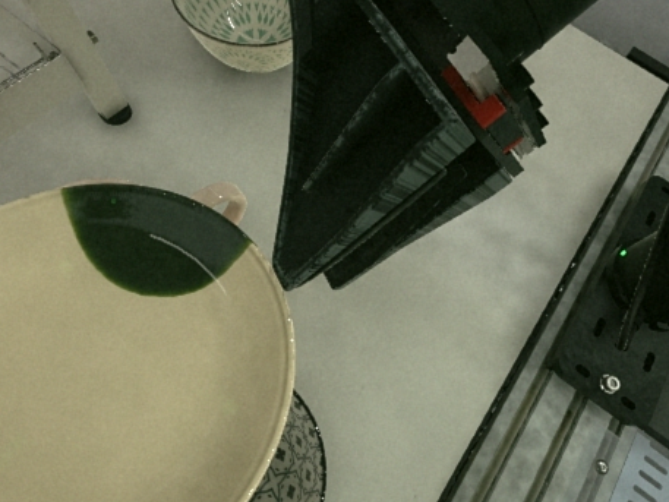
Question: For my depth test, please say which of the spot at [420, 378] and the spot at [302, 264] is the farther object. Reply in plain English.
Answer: The spot at [420, 378] lies farther out.

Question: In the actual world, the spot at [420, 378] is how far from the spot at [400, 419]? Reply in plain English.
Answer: Roughly 3.1 cm.

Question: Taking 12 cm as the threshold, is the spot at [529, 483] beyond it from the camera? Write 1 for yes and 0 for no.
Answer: 1

